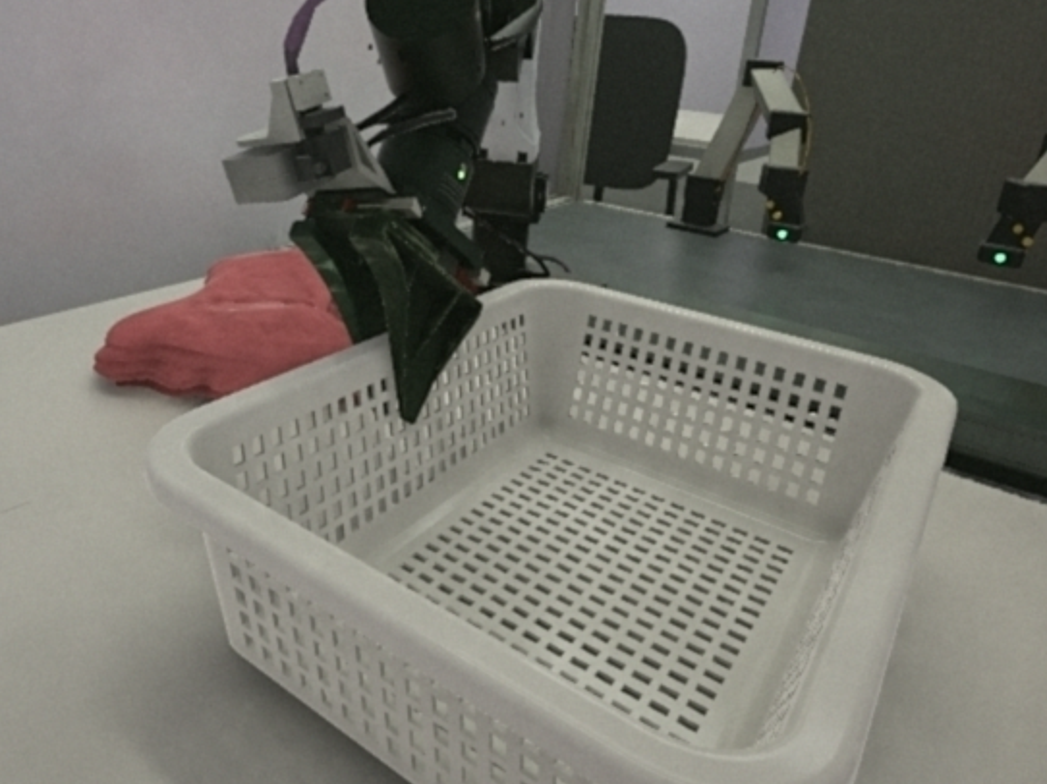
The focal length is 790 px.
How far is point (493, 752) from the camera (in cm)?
25.2
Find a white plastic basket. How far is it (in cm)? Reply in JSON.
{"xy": [800, 692], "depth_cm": 21.9}
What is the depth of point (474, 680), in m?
0.217
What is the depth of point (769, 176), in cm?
115.5
